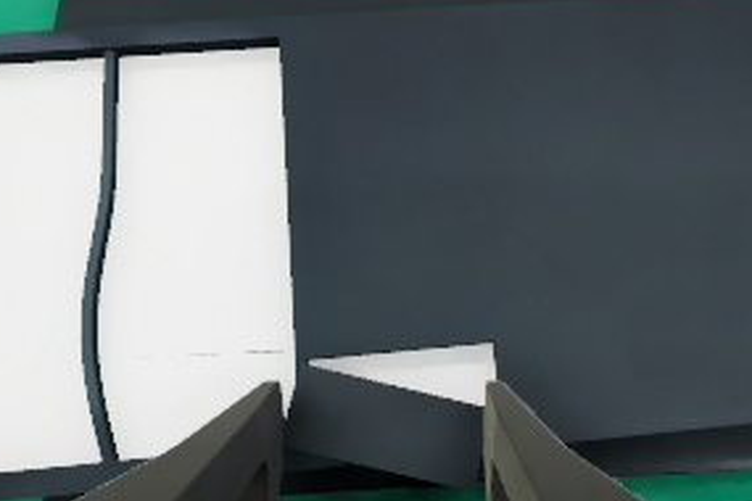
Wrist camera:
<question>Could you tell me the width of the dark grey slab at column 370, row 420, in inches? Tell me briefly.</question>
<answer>About 0.6 inches across.</answer>
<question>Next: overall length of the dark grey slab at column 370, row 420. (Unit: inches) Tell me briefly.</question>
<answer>I'd put the dark grey slab at column 370, row 420 at 1.4 inches.</answer>
